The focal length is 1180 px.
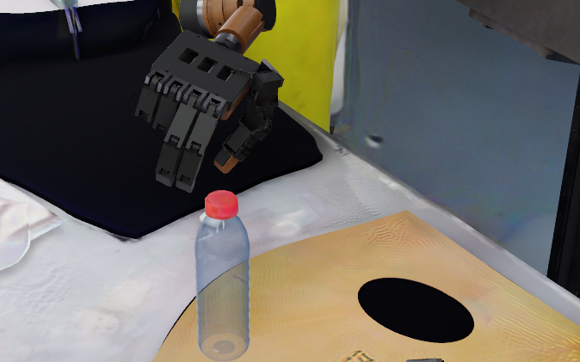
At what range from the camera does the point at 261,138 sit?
1.731 m

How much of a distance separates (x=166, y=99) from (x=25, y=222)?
282mm

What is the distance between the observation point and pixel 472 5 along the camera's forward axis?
1.621 m

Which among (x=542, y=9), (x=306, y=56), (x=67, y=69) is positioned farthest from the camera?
(x=306, y=56)

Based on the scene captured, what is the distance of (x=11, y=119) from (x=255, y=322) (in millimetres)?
698

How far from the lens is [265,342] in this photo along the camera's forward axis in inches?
59.77

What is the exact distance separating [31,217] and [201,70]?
1.094 feet

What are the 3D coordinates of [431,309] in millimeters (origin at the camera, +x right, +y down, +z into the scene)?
(190, 172, 1588)

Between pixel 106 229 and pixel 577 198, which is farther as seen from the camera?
pixel 577 198

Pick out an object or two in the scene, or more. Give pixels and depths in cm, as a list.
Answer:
- water bottle (228, 304): 143.5 cm

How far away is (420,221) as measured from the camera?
1.768m

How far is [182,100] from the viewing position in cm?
165.8

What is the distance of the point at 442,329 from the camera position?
5.088 ft

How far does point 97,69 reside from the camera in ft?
7.193

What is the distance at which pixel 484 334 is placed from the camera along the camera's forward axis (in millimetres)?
1541

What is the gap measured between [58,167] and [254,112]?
1.201ft

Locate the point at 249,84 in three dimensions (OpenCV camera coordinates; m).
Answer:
(-0.059, -0.139, 1.712)

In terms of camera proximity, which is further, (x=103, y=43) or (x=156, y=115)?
(x=103, y=43)
